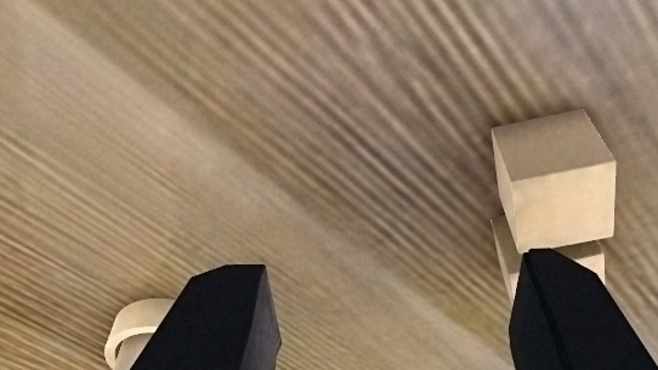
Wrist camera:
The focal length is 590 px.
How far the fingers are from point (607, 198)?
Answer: Approx. 8 cm
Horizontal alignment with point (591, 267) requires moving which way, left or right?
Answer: Right
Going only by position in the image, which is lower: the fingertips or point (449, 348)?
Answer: Point (449, 348)
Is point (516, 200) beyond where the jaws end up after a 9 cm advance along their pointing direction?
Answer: No
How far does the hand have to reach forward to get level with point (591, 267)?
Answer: Approx. 5 cm
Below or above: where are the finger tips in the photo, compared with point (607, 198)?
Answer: Below
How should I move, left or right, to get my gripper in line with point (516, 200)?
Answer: Right
